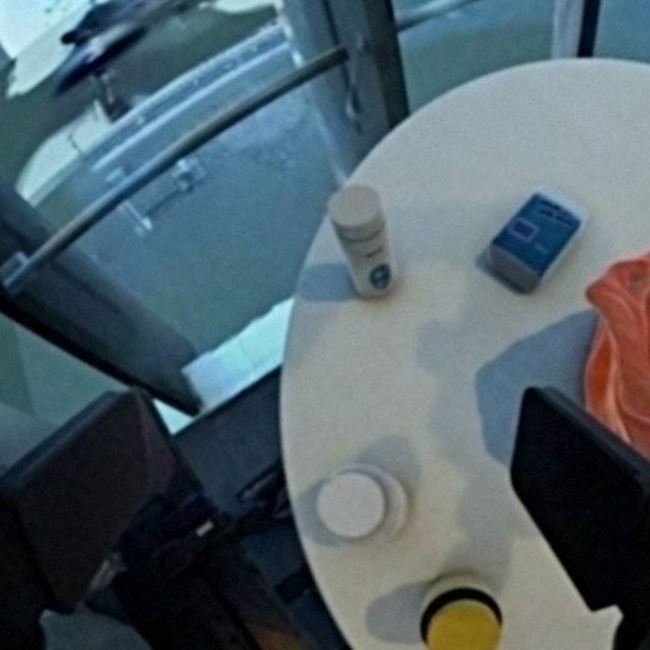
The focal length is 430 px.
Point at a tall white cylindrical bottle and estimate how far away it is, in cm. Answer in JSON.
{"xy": [367, 252], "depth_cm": 34.1}
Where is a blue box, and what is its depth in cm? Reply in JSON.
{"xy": [547, 233], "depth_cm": 36.1}
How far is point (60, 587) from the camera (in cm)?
4.1
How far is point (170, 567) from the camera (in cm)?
35.0
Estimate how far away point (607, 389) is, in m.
0.268
